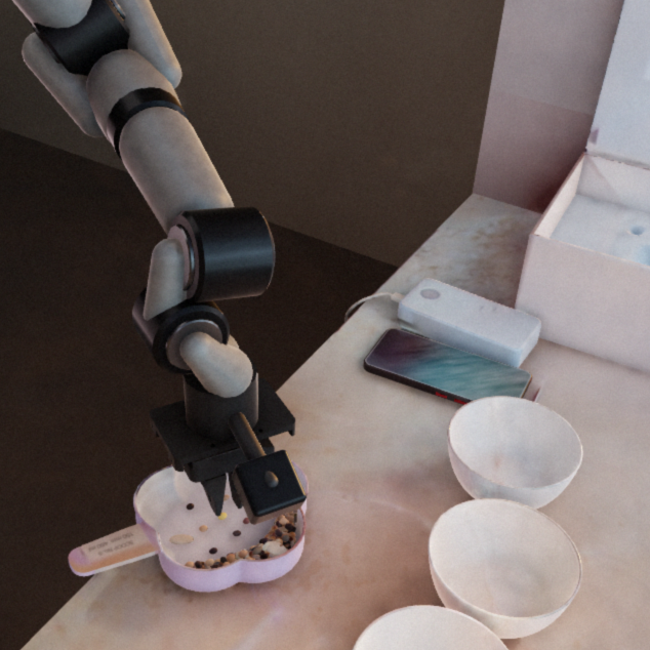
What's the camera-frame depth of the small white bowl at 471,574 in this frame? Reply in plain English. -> That's 77.5 cm.
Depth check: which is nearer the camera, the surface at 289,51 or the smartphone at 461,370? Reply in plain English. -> Pretty sure it's the smartphone at 461,370.
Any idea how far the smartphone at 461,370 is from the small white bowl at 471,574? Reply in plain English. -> Around 25.9 cm, point to point.
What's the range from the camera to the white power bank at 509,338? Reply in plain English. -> Around 99.6 cm.
